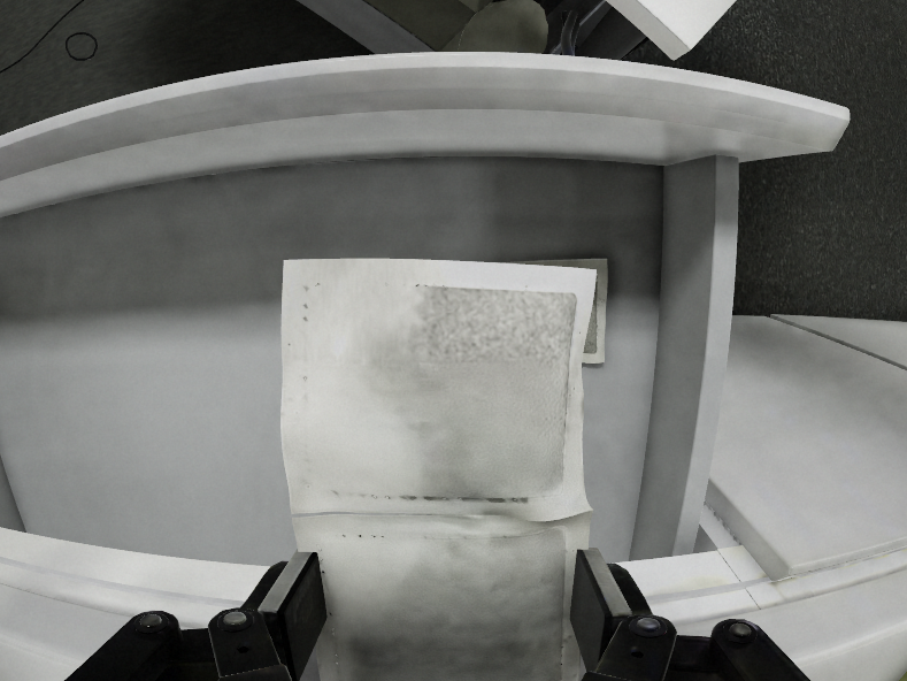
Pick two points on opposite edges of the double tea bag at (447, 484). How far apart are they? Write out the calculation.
Physical size ≈ 7.5 cm
Endpoints: (287, 482), (583, 487)
Size in pixels = √((583 - 287)² + (487 - 482)²) = 296 px
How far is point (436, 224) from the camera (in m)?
0.287
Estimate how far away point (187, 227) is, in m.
0.282
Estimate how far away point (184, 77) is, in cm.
85.6
